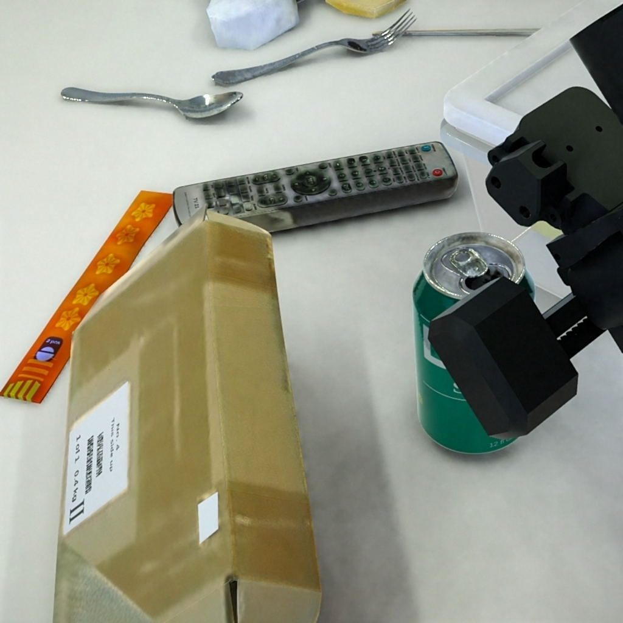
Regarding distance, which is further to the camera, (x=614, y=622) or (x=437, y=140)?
(x=437, y=140)

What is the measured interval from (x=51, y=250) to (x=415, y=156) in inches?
10.75

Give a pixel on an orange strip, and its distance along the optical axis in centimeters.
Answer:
(105,263), 85.5 centimeters

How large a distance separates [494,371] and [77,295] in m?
0.402

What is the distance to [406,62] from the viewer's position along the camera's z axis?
40.42 inches

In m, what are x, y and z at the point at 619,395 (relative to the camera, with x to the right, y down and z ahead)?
(0.184, 0.050, 0.725)

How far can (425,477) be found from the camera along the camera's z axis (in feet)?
2.271

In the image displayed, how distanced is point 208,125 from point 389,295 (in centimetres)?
26.0

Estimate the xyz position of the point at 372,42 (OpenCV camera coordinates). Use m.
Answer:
(0.053, -0.233, 1.052)

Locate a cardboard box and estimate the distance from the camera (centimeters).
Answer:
[167, 465], 58.8 centimeters

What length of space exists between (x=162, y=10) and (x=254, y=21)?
0.117m

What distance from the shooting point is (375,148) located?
0.938 meters

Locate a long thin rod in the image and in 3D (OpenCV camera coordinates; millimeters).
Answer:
[452,31], at (122, -242, 1049)

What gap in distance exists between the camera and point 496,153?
0.526 m

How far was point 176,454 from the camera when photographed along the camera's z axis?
0.588 m

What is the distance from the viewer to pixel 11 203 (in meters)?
0.926

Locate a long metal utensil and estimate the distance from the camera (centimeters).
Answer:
[219, 76], 102.8 centimeters

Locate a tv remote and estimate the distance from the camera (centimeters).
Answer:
(289, 206), 85.5 centimeters

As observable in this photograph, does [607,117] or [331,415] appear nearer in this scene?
[607,117]

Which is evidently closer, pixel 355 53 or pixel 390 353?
pixel 390 353

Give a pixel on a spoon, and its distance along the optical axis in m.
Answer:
(223, 102), 0.990 m

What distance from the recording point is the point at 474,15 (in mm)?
1075

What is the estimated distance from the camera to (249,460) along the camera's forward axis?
0.564 m
